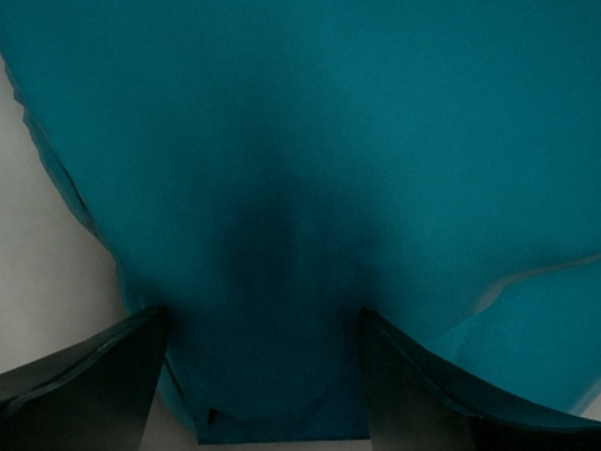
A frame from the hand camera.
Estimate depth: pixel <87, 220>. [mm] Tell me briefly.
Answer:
About 142 mm from the camera.
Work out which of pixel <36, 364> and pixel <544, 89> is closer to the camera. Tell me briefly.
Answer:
Should be pixel <36, 364>.
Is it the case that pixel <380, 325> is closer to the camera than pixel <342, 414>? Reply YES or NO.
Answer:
YES.
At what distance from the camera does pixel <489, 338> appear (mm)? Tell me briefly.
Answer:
156 mm or so.
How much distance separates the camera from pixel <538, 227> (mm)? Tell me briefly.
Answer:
I'd estimate 142 mm.
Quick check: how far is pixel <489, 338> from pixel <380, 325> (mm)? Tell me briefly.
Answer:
It's about 54 mm.
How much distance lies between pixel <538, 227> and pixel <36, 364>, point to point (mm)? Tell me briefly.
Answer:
I get 138 mm.
